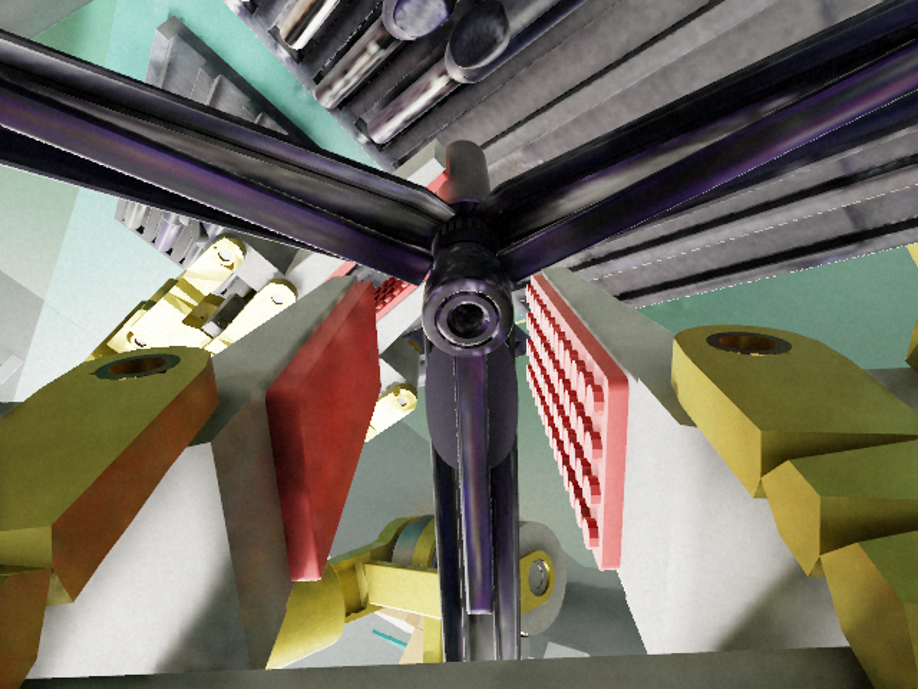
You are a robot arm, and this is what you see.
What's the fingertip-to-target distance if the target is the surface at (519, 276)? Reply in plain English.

The separation between the fingertips and the surface at (519, 276) measures 2.2 cm.

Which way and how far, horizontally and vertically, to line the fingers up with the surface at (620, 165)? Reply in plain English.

The sideways and vertical offset from the gripper's axis to the surface at (620, 165) is 3.5 cm to the right and 3.0 cm up.

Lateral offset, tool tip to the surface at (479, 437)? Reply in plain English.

The sideways correction needed to align the end effector with the surface at (479, 437) is 0.7 cm to the right.

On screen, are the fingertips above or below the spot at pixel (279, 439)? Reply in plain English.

In the shot, the fingertips are above the spot at pixel (279, 439).

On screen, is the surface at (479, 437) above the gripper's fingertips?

No.

